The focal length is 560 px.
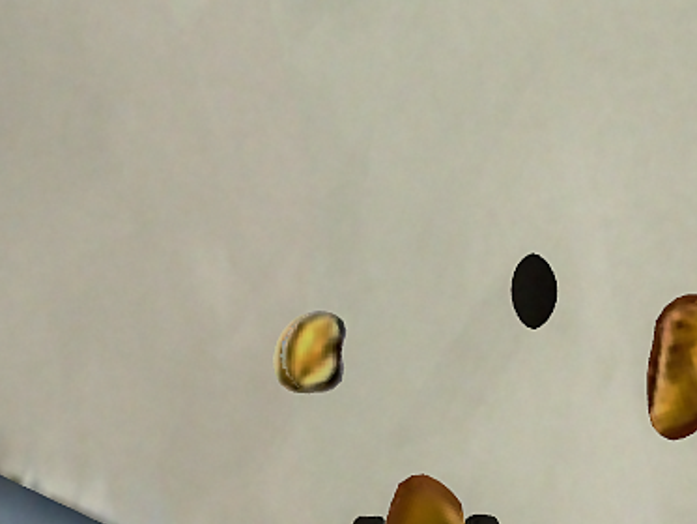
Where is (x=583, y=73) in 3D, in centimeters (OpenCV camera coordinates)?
(6.5, -5.1, 15.1)

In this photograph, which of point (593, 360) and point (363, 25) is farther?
point (363, 25)

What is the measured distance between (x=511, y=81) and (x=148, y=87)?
96mm

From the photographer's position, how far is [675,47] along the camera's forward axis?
0.150m

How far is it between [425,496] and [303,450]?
50 mm

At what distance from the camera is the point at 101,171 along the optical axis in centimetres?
15.7

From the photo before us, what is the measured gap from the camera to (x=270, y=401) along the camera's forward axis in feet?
0.468

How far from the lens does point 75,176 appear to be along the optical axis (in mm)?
158

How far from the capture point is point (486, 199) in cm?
14.7

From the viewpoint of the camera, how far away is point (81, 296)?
152 mm

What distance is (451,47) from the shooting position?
0.156 metres

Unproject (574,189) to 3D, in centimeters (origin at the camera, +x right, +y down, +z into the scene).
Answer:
(6.1, -1.9, 14.6)

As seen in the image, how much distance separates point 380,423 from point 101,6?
0.434 ft

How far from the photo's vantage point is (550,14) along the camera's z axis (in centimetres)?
15.5

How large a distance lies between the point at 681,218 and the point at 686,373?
0.041 meters

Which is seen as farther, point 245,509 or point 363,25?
point 363,25

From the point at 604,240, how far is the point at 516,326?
0.109 ft

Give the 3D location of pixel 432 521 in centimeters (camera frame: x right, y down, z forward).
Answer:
(1.5, 4.6, 9.6)

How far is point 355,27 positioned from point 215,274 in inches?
3.00

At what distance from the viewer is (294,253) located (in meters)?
0.149
